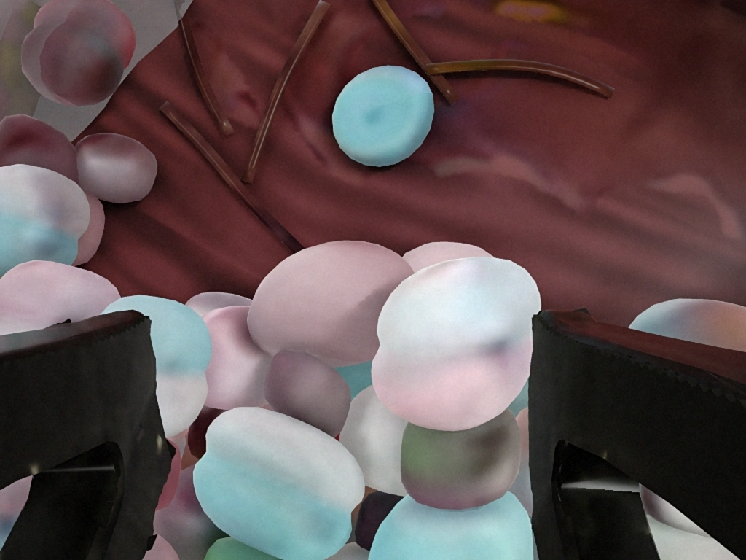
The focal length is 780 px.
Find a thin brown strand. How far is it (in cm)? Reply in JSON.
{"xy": [538, 65], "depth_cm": 21.9}
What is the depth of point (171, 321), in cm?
14.3
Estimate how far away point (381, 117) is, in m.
0.207
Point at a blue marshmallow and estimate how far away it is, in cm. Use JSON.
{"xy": [401, 114], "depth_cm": 20.7}
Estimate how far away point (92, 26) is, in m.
0.193
